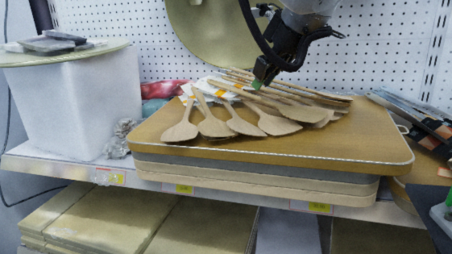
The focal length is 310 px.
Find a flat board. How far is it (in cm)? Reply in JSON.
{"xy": [149, 165], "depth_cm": 74.3}
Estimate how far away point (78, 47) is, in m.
0.82
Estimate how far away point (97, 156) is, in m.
0.90
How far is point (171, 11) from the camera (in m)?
0.98
